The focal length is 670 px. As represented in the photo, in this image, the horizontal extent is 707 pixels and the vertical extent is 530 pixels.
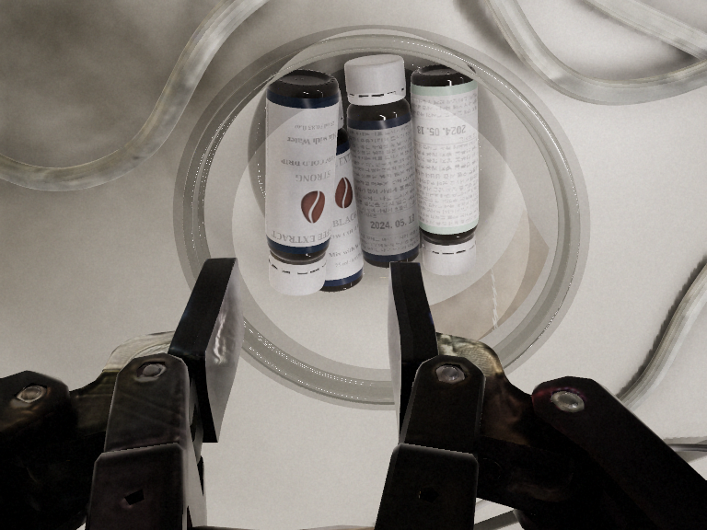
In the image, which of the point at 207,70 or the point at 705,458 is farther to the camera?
the point at 705,458

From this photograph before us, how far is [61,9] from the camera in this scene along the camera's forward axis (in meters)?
0.250

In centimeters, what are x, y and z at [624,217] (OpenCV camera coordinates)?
(11.3, -2.0, 28.0)

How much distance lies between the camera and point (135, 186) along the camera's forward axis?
281 mm

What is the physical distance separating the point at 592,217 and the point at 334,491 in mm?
193

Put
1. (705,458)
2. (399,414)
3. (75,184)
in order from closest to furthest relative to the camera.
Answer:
(399,414), (75,184), (705,458)

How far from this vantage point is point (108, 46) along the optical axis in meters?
0.255

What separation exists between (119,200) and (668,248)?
23.4cm

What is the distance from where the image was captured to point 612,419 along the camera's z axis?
10.3cm

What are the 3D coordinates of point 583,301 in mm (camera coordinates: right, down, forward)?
(102, 16, 299)

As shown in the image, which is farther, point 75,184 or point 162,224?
point 162,224

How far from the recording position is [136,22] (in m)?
0.251

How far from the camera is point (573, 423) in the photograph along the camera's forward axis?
0.103 meters

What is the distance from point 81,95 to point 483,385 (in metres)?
0.218

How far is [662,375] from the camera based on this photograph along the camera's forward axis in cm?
30.5

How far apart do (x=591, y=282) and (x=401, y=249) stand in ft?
0.304

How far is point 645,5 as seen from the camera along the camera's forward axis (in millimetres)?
234
